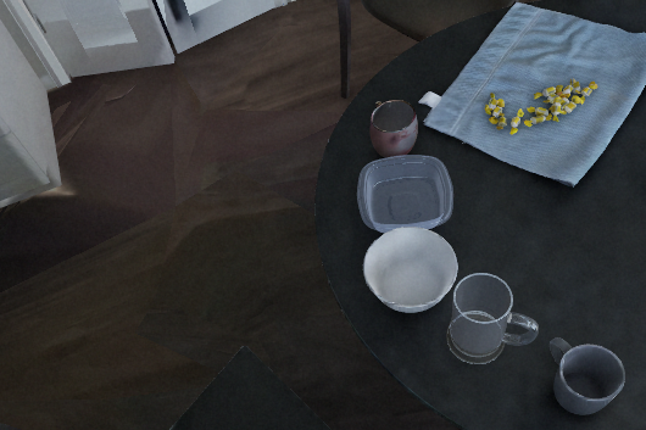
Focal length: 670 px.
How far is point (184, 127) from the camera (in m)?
2.592
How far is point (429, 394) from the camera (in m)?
1.122
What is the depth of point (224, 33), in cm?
282.9
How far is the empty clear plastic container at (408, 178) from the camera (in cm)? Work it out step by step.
Real span ≈ 17.8 cm
Edges: (357, 196), (453, 188)
Span in pixels = √((453 − 357)² + (196 − 188)²) = 96 px
Depth = focal length × real span / span in pixels = 670 × 17.8 / 96 = 124.2 cm
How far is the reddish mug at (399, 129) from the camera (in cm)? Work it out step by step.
Real span ≈ 9.3 cm
Edges: (369, 129), (418, 129)
Span in pixels = 418 − 369 = 49 px
Depth = focal length × real span / span in pixels = 670 × 9.3 / 49 = 127.2 cm
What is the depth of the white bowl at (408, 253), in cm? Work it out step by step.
Real span ≈ 15.9 cm
Edges: (379, 236), (441, 298)
Span in pixels = √((441 − 379)² + (298 − 236)²) = 88 px
Depth = focal length × real span / span in pixels = 670 × 15.9 / 88 = 121.1 cm
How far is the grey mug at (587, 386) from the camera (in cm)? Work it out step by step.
Real span ≈ 10.4 cm
Edges: (587, 345), (587, 413)
Span in pixels = 413 − 345 = 68 px
Depth = focal length × real span / span in pixels = 670 × 10.4 / 68 = 102.5 cm
